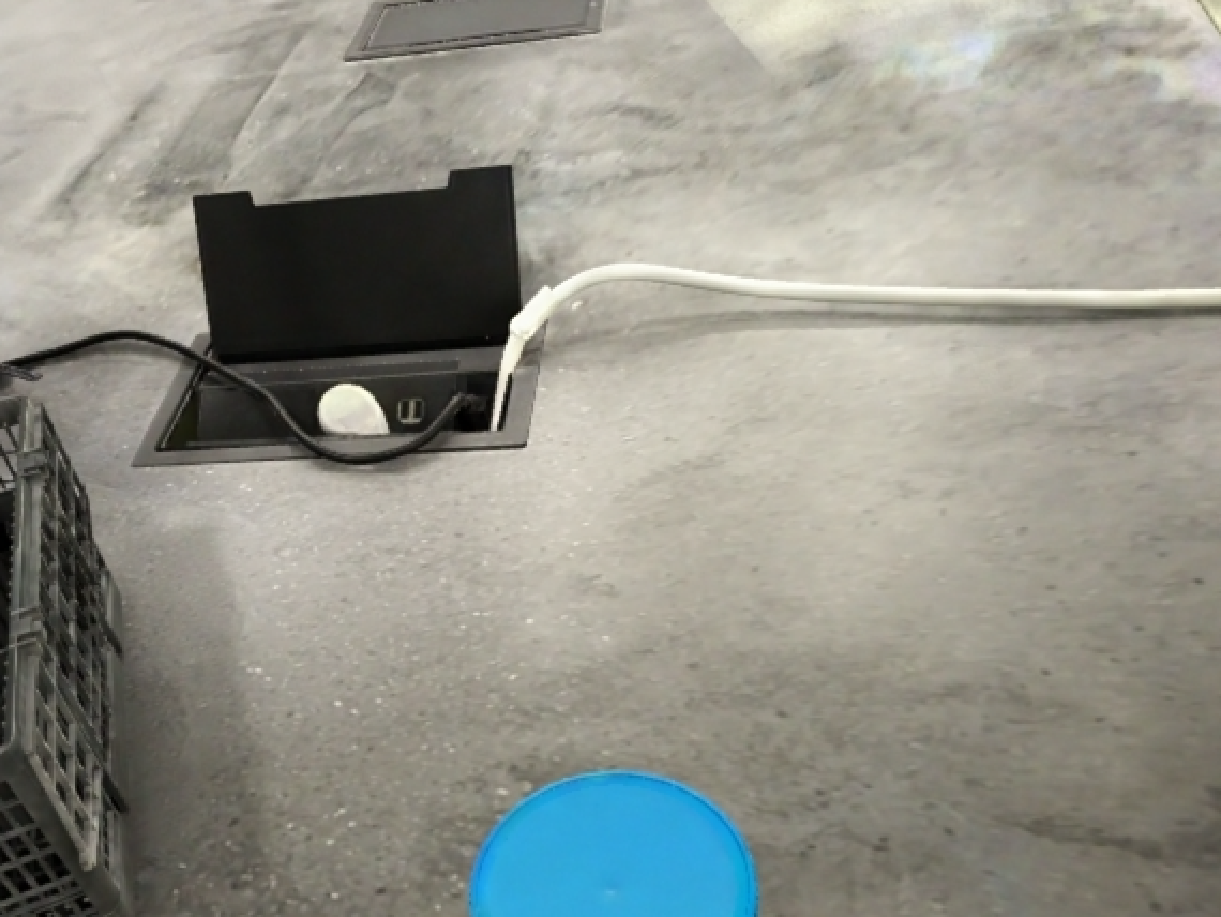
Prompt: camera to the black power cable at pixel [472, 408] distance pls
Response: Its depth is about 695 mm.

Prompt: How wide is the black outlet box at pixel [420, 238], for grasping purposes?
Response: The black outlet box at pixel [420, 238]: about 88 mm.

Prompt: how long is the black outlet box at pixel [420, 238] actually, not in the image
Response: It comes to about 199 mm.

